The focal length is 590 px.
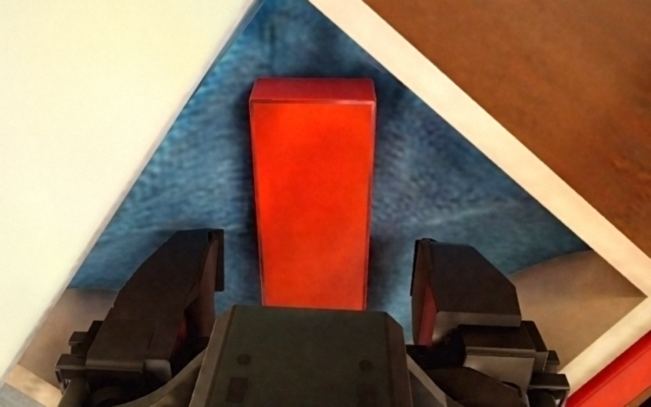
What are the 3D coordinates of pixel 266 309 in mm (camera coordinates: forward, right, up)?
(88, -9, -16)

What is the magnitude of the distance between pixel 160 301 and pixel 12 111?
4.7 cm

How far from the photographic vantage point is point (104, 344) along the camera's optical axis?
4.35 inches

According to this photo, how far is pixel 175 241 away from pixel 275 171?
29 millimetres

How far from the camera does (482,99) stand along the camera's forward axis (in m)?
0.192

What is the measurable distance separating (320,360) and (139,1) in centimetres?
5.7

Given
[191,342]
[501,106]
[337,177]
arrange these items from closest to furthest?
[191,342] → [337,177] → [501,106]

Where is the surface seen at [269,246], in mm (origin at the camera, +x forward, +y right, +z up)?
(152, -14, -11)

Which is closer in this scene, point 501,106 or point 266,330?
point 266,330

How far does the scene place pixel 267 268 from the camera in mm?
155

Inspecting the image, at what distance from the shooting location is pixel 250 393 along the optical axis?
0.073 m

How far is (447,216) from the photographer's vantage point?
0.159 meters

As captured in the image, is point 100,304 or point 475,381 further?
point 100,304

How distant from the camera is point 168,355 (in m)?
0.110

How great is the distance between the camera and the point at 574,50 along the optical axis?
0.186m

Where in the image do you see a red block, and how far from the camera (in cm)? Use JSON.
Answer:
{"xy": [330, 200], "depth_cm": 14.4}

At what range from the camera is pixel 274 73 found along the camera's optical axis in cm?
14.4

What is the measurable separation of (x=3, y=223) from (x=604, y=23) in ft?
0.570
